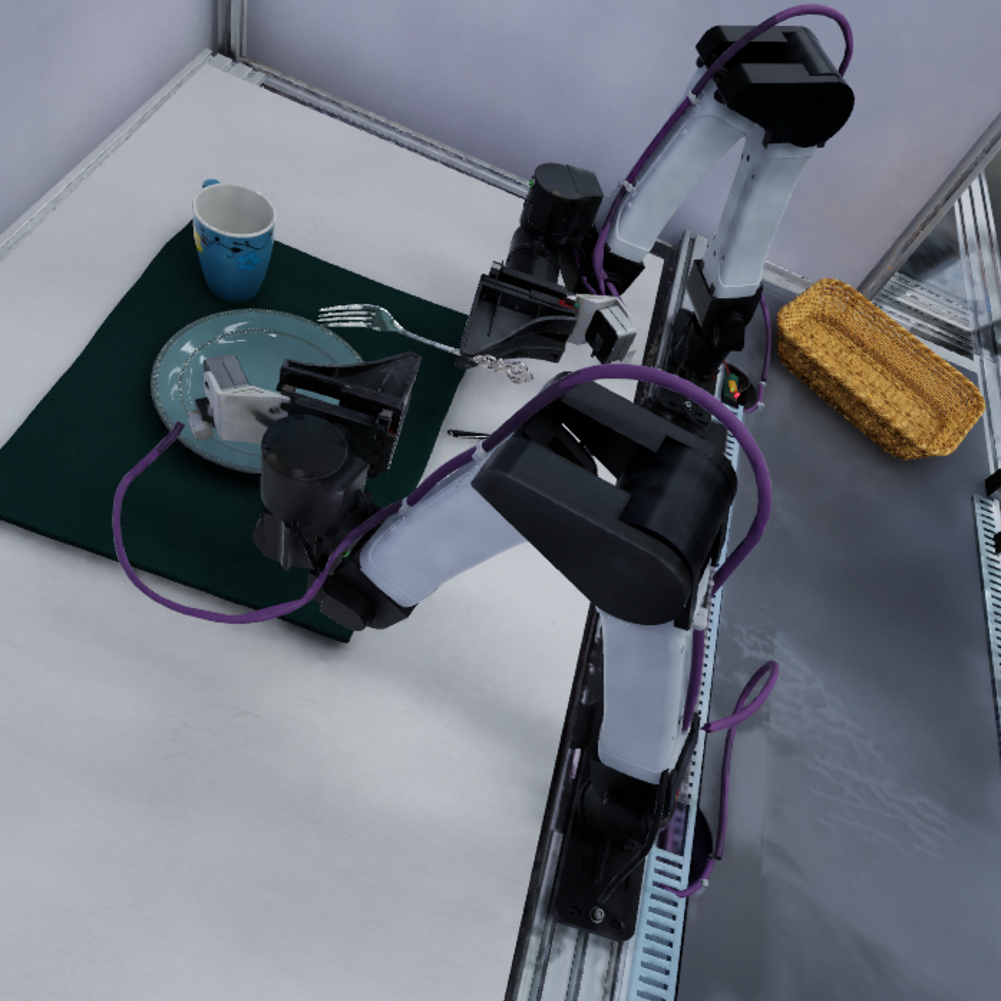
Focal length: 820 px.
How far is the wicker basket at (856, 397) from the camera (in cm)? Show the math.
Physical span ≈ 30.0 cm
Edges: (787, 303), (960, 442)
Span in the image = √((960 − 787)² + (442 − 303)²) = 222 px
Depth = focal length × physical span ÷ span in the image = 820 × 30.0 ÷ 222 = 110.8 cm
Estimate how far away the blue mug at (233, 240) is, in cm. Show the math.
Physical span ≈ 12.2 cm
Edges: (233, 183), (233, 302)
Span in the image = 302 − 183 = 119 px
Depth = focal length × physical span ÷ span in the image = 820 × 12.2 ÷ 119 = 84.1 cm
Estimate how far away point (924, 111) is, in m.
1.07
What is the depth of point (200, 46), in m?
1.18
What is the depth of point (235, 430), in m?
0.67
